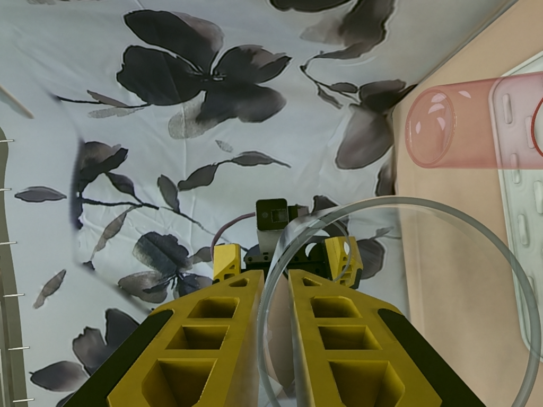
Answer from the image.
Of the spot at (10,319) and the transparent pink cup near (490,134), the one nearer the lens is the transparent pink cup near (490,134).
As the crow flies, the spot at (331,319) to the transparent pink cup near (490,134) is 7.9 inches.
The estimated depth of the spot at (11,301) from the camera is 53.8 inches.
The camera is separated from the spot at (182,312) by 2.5 inches.
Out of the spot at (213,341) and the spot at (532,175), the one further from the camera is the spot at (532,175).
